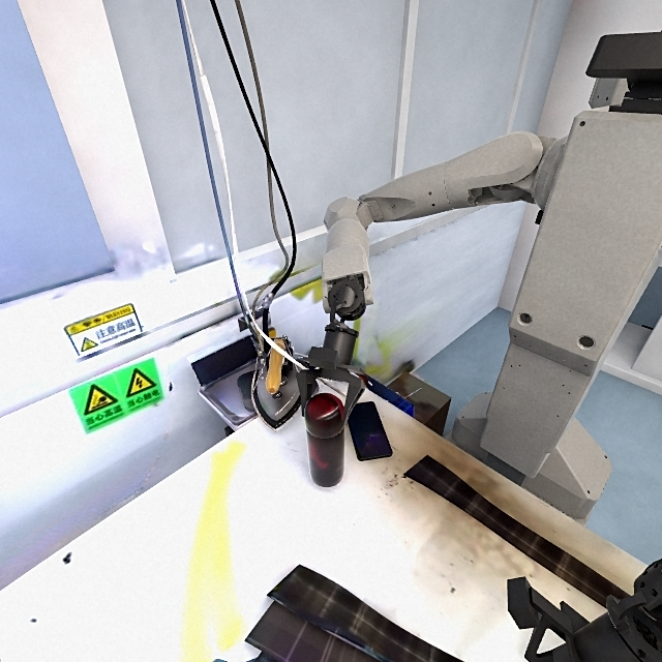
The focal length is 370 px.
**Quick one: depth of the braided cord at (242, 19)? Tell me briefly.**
Maybe 75.4 centimeters.

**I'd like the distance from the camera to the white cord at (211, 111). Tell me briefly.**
Close to 65.7 centimeters.

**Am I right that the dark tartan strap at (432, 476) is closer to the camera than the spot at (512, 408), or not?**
yes

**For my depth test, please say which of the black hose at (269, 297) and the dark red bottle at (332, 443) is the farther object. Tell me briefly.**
That would be the black hose.

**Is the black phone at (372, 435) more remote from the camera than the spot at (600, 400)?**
no

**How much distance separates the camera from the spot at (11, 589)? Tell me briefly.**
The depth is 59.3 centimeters.

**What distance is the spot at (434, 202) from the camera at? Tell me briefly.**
That's 89.3 centimeters.

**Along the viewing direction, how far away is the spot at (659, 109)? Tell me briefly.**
The spot at (659, 109) sits about 54.3 centimeters away.

